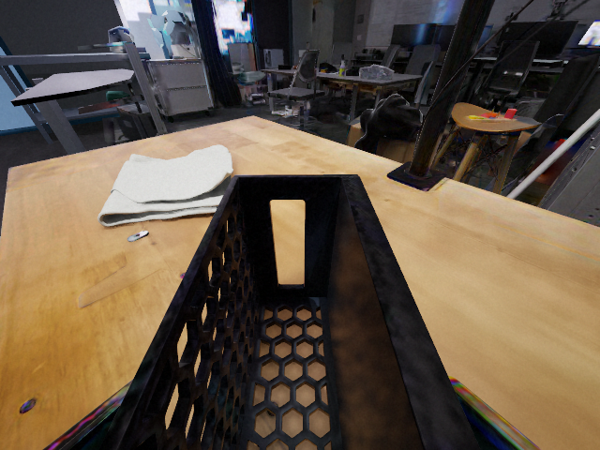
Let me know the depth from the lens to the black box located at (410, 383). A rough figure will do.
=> 6 cm
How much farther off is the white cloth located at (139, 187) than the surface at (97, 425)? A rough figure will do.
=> 30 cm
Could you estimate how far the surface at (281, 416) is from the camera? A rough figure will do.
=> 15 cm
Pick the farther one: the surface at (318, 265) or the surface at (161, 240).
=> The surface at (161, 240)
